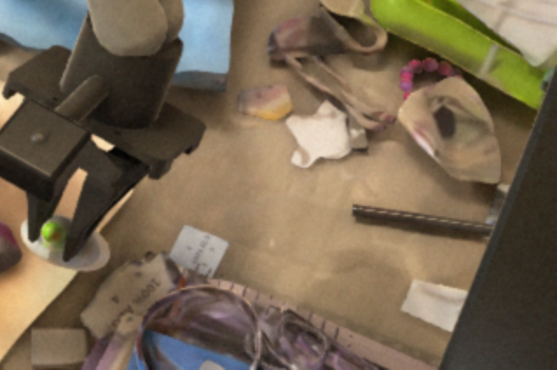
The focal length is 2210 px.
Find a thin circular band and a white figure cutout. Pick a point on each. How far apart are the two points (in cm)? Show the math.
Thin circular band: at (189, 290), depth ~ 133.5 cm
White figure cutout: at (332, 133), depth ~ 142.5 cm
Gap in the image plane ~ 13.4 cm
Depth gap = 142.5 - 133.5 = 9.0 cm
Total distance = sqrt(gap in the image plane**2 + depth gap**2) = sqrt(13.4**2 + 9.0**2) = 16.1 cm
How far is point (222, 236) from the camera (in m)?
1.41
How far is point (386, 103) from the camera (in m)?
1.44
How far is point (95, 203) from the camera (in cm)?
121.9
